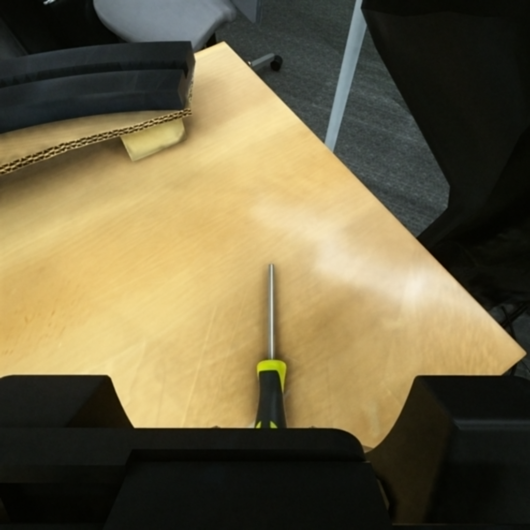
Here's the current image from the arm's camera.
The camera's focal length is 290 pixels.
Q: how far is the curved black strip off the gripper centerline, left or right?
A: Close to 14.1 cm to the left.
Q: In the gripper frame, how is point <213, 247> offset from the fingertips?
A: Move 4.5 cm to the left, 5.5 cm up and 14.0 cm forward.
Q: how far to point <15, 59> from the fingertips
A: It measures 36.2 cm.
